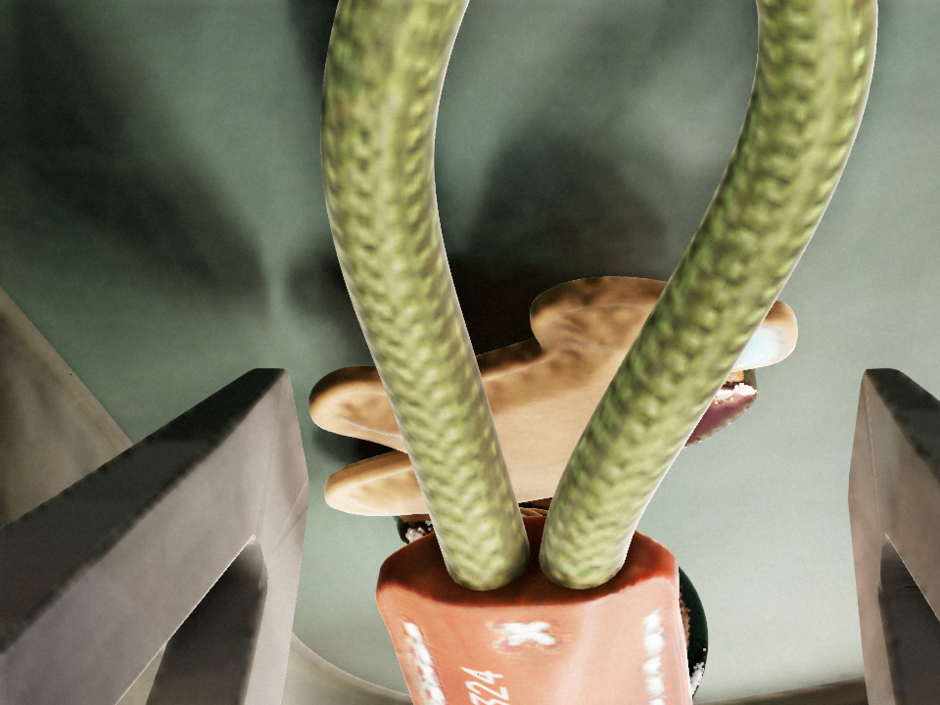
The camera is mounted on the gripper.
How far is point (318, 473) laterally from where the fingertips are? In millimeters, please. Left 30 millimetres.
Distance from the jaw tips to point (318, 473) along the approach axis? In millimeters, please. Around 23 millimetres.
